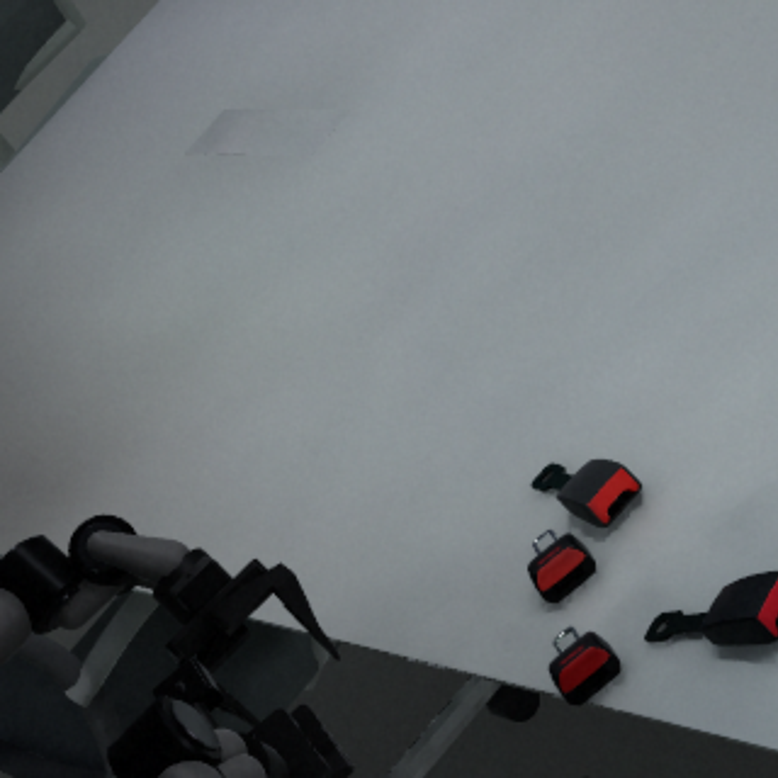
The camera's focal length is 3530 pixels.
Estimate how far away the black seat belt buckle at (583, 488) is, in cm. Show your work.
Real size ≈ 5.2 cm
Opposite edges: (569, 512), (603, 459)
Size in the image = sqrt((603 - 569)^2 + (512 - 459)^2) = 63 px
Distance from the camera = focal length * real size / size in the image = 3530 * 5.2 / 63 = 291.4 cm
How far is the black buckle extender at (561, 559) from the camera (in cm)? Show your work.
Real size ≈ 5.1 cm
Opposite edges: (532, 581), (583, 544)
Size in the image = sqrt((583 - 532)^2 + (581 - 544)^2) = 63 px
Distance from the camera = focal length * real size / size in the image = 3530 * 5.1 / 63 = 285.8 cm
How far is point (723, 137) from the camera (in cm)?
329.4
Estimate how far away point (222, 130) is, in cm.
411.1
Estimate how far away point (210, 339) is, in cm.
368.8
